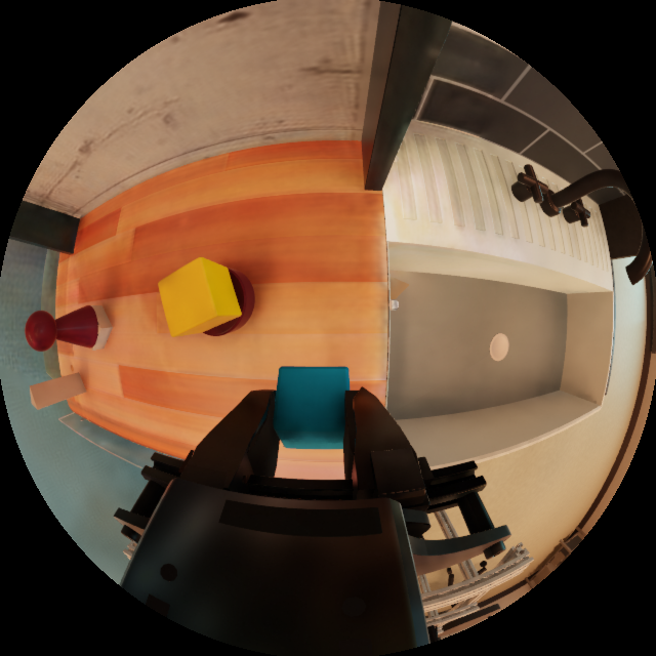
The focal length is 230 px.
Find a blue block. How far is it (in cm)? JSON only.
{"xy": [317, 407], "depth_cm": 8.0}
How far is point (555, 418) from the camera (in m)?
0.155
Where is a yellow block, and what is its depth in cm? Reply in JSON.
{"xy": [185, 289], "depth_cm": 8.9}
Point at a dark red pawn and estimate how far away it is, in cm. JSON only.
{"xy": [81, 321], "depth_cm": 10.8}
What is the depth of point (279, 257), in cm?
13.3
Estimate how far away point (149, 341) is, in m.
0.139
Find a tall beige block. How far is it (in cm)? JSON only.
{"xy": [77, 386], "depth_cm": 13.5}
